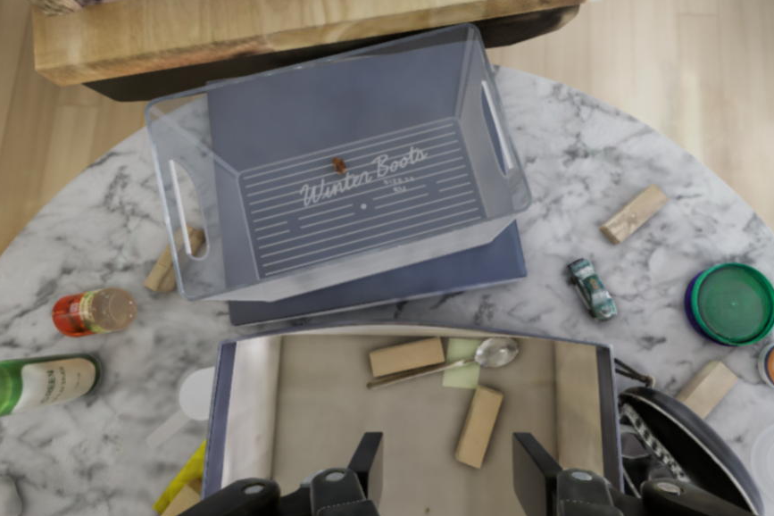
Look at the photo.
Needed: the hand-frame displacement taking the fingertips to the clear plastic container located at (413,117).
=> left by 1.9 cm, then up by 25.2 cm, then forward by 20.6 cm
How far is the green lid located at (723,306) in front of your fingers, counting only the gripper's forward direction?
=> 24.6 cm
Measured only along the gripper's pointing direction, how far away from the fingertips is the green bottle located at (19,380)?
=> 17.3 cm
What's the along-axis gap between the gripper tips and point (156,387)?
=> 25.5 cm
